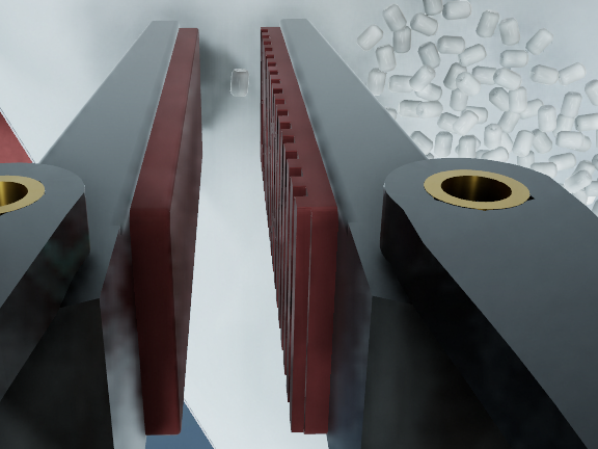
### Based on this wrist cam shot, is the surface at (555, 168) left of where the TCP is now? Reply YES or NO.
NO.

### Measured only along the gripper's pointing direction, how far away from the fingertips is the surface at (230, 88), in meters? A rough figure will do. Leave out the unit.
0.01

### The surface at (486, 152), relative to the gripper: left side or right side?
right

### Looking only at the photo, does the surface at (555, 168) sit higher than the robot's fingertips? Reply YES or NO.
NO.

